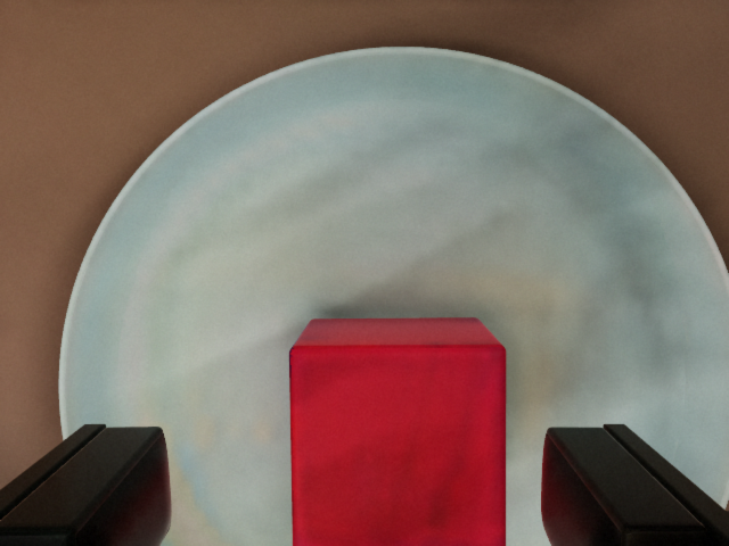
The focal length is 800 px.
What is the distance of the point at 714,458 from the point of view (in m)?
0.216

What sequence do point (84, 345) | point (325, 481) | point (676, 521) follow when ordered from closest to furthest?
point (676, 521) → point (325, 481) → point (84, 345)

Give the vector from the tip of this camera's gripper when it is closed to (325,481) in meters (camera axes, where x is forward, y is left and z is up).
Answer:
(0.028, 0.007, -0.012)

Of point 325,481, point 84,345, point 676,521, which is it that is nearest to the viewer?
point 676,521

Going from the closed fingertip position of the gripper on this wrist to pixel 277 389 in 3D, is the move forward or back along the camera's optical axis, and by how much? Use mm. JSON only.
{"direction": "forward", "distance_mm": 78}

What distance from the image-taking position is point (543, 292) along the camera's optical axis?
230 mm

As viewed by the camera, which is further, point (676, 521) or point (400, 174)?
point (400, 174)

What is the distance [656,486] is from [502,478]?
7.2 cm

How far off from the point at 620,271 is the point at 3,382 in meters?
0.183

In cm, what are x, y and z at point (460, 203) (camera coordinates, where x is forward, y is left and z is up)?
(22.8, -2.7, 2.0)

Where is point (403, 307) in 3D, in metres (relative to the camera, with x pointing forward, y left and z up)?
(0.231, -0.011, -0.010)

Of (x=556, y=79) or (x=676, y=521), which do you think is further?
(x=556, y=79)

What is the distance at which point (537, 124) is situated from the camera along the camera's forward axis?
21.8 centimetres

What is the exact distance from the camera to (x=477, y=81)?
0.212 meters

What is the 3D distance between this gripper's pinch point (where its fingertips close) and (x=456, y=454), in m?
0.035

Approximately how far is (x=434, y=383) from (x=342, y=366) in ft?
0.070

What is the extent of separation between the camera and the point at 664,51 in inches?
8.90

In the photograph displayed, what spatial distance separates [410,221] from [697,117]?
0.284ft

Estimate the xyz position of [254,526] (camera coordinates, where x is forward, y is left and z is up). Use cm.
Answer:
(23.7, 3.3, -7.5)

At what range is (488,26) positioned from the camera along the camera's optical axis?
0.227 meters

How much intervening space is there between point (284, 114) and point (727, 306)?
12.8 cm

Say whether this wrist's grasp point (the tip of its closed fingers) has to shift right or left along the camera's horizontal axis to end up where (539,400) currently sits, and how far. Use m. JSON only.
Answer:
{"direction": "right", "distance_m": 0.052}

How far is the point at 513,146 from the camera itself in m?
0.225

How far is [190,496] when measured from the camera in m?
0.236

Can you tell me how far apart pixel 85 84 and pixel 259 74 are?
50mm

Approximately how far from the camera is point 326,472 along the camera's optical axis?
18.3 centimetres

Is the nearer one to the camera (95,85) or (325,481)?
(325,481)
